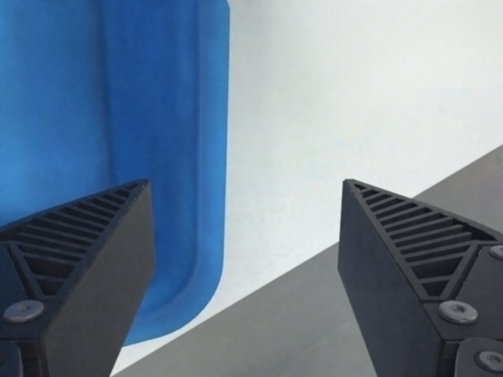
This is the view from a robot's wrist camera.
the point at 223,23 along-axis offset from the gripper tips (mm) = 39
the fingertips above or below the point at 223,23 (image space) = below
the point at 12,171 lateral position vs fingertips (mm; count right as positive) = -102
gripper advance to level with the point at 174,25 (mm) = 49
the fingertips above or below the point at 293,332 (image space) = above
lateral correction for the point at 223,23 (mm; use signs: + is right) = -8
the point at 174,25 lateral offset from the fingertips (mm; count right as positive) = -24
